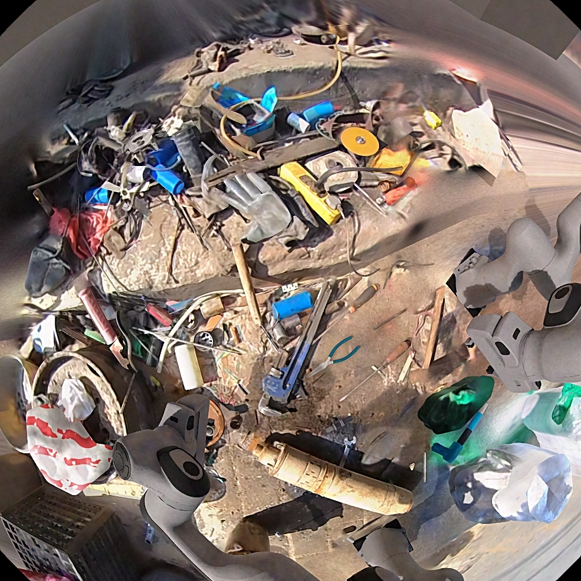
How far is the yellow power strip at (318, 198) located from pixel (488, 261)? Reply in plain English. The segment joining the yellow power strip at (318, 198) and pixel (488, 261) has a length of 63.0 centimeters.
How far is the grey work glove at (278, 221) located from the black plastic crate at (97, 522)? Reply in plain English. The segment joining the grey work glove at (278, 221) and the black plastic crate at (97, 522) has a length of 108.5 centimeters.
How far is the clear plastic bag at (476, 490) located from the wooden hammer handle at (251, 296)? Reply in plain English. The segment joining the clear plastic bag at (476, 490) and the wooden hammer handle at (251, 296) has a length of 95.8 centimeters.
How far is pixel (200, 494) located from pixel (455, 492)? Reply in plain English. The segment joining pixel (200, 494) and pixel (455, 492) has a length of 80.8 centimeters.
How far is pixel (281, 395) located from pixel (442, 401)? Reply in plain English. The segment joining pixel (281, 395) and pixel (442, 401) has a length of 46.8 centimeters.
How far is pixel (364, 480) located from pixel (483, 274)? Reply in plain English. The segment joining pixel (364, 480) and pixel (483, 274) has a length of 70.2 centimeters.
I'd like the distance from the camera to the wooden hammer handle at (251, 296). Reply in plain English. The camera sees the wooden hammer handle at (251, 296) at a depth of 67.3 centimeters.
Guess how far the black plastic crate at (97, 522) is from the lens. Reply in plain English. In camera coordinates, the black plastic crate at (97, 522) has a depth of 46.6 centimeters.
